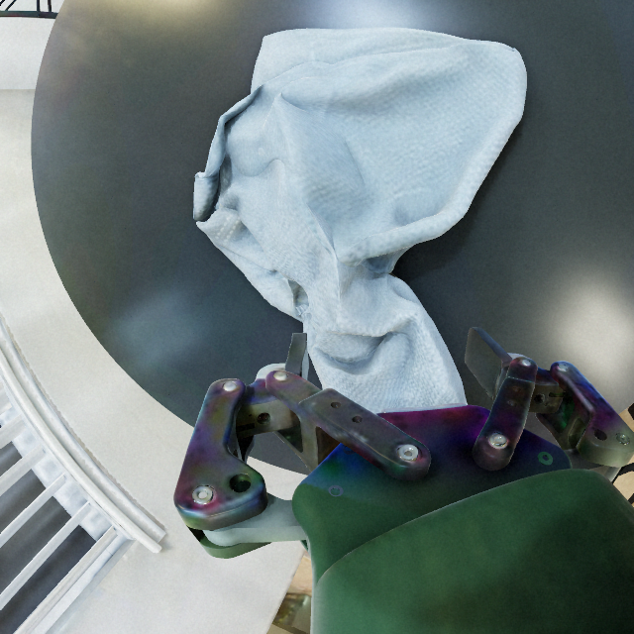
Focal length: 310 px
<question>How much should the claw move across and up or down to aim at the light blue cloth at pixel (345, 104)? (Unit: centimeters) Number only. Use signs: + is right and up.</question>
<answer>[-1.9, +14.5]</answer>
<question>Given the gripper's current pointing direction, how far ahead of the fingertips is the light blue cloth? (Unit: centimeters) Number only.</question>
<answer>7.7</answer>
<question>How far must the end effector travel sideways and vertically to aim directly at the spot at pixel (610, 227)? (Unit: centimeters) Number only. Count right and up as positive.</question>
<answer>[+20.2, +8.0]</answer>
<question>What does the arm have to do, in the gripper's frame, to bring its fingertips to the spot at pixel (560, 265)? (Unit: centimeters) Number only. Count right and up and forward as positive.</question>
<answer>[+15.8, +3.9, +4.6]</answer>
<question>Aligning with the spot at pixel (345, 356). Lateral correction? Vertical correction? (Unit: centimeters) Number only. Positive means right and up.</question>
<answer>[-1.7, -4.0]</answer>
<question>In the approach direction, what's the distance between the fingertips and the spot at pixel (610, 227)? (Unit: centimeters) Number only.</question>
<answer>3.2</answer>
<question>The spot at pixel (345, 356): how far in front of the fingers, along the direction the hand points? (Unit: centimeters) Number only.</question>
<answer>5.1</answer>
